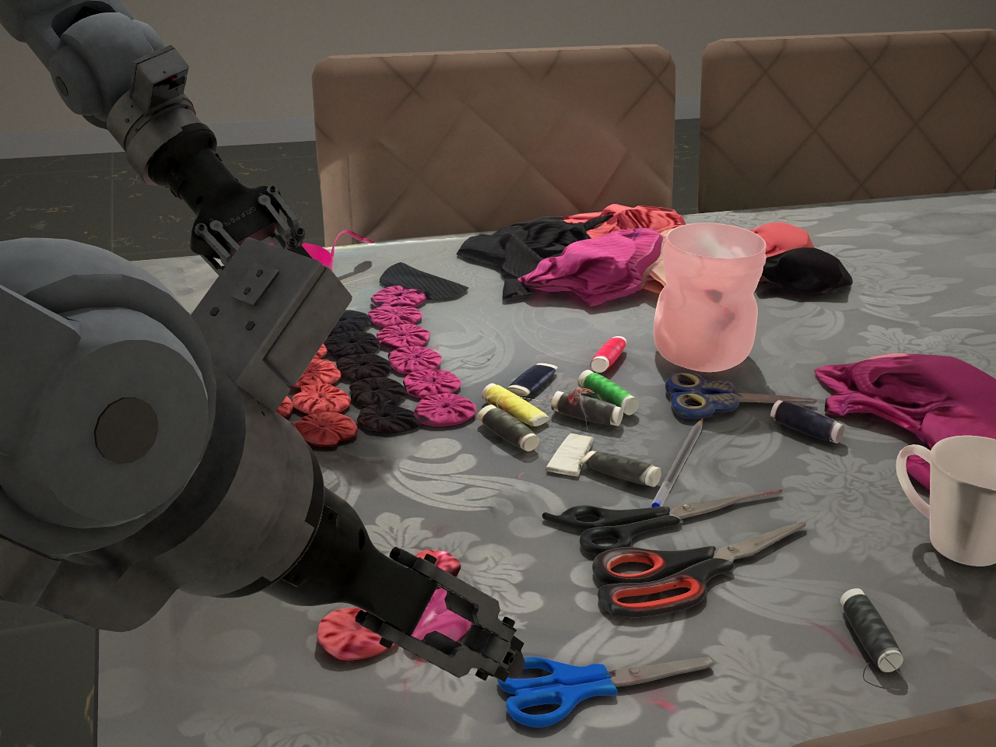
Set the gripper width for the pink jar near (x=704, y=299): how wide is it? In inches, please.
approx. 3.3 in
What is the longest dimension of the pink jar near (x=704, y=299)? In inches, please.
approx. 5.5 in
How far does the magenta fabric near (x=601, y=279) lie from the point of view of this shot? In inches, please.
approx. 46.6 in
